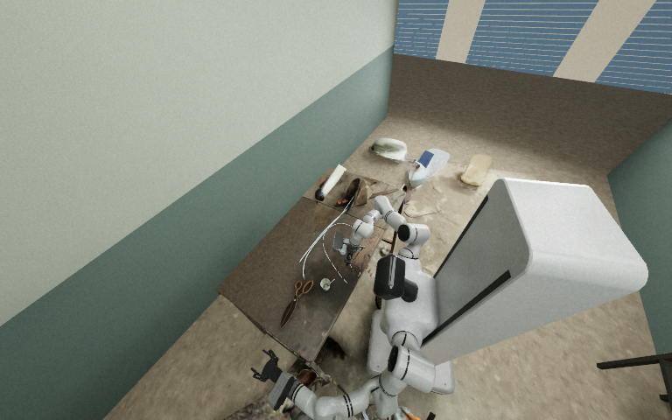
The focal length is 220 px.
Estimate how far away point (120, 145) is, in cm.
103.9
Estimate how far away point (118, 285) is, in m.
1.248
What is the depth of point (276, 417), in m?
1.166
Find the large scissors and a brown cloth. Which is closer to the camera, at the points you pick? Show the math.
Large scissors: pixel (287, 314), depth ≈ 109.8 cm
Brown cloth: pixel (360, 199), depth ≈ 147.7 cm
Depths: 109.8 < 147.7
Closer to the camera: large scissors
